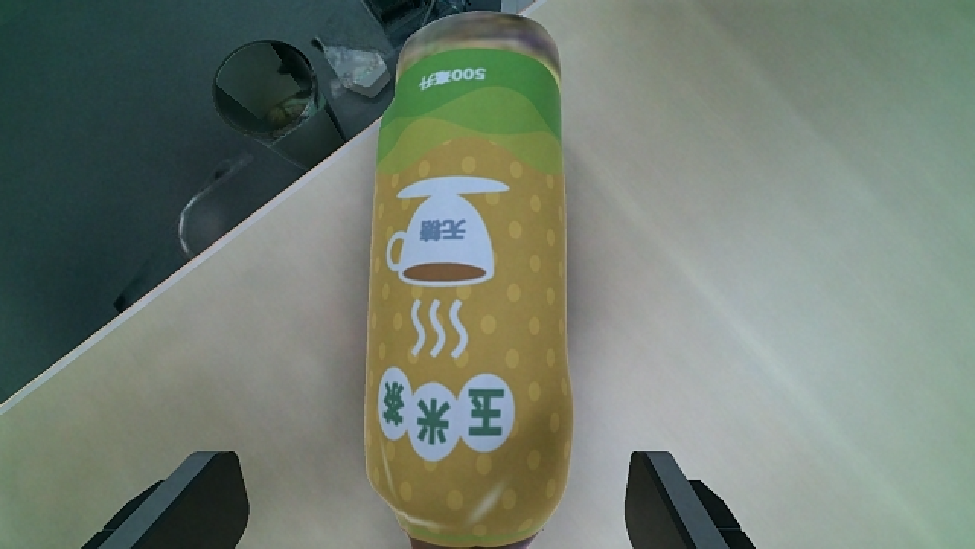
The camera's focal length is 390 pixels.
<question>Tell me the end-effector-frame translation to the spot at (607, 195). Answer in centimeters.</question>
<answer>right by 7, up by 5, forward by 10</answer>
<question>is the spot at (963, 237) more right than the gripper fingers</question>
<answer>yep</answer>
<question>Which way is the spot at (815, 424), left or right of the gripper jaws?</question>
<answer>right</answer>
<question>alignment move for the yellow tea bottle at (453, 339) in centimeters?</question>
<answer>right by 0, up by 2</answer>
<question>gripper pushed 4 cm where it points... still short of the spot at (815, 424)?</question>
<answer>yep</answer>
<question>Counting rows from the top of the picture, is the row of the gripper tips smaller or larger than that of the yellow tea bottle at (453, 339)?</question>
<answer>larger</answer>
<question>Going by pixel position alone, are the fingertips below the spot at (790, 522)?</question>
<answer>nope</answer>
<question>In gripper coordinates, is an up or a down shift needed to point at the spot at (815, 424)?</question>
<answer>down</answer>
